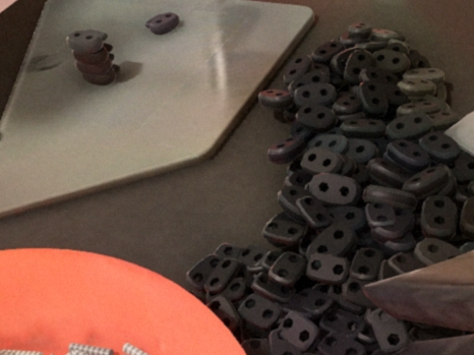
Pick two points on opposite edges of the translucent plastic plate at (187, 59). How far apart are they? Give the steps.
Real span ≈ 19.4 cm
Edges: (4, 112), (311, 25)
Span in pixels = sqrt((311 - 4)^2 + (112 - 25)^2) = 319 px
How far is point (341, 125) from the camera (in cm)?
30.9
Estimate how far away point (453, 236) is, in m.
0.250
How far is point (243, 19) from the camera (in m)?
0.430
